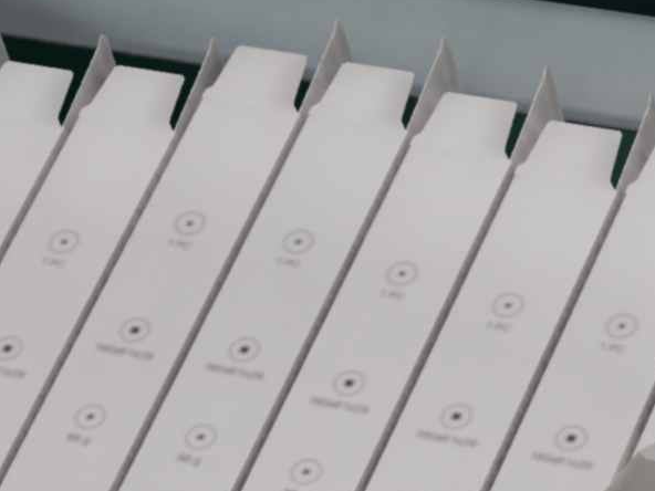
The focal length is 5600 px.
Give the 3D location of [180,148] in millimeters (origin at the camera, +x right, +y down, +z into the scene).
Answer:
(-39, -26, 1511)

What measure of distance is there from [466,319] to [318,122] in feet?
0.28

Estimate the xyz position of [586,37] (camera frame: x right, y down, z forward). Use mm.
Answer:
(74, -59, 1591)

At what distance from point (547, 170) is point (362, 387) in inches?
3.29

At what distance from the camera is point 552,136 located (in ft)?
4.88

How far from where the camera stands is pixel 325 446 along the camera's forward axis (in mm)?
1430

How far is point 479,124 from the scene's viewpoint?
1.50m

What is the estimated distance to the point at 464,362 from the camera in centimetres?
143.9

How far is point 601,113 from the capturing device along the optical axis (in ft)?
5.15

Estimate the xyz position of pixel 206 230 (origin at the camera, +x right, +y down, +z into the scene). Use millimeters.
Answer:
(-32, -4, 1489)

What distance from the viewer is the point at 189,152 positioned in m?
1.51

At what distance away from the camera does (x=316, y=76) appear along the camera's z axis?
1520 millimetres

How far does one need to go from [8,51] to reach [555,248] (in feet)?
0.79

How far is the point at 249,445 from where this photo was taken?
1.44 m

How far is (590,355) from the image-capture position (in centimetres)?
143.2
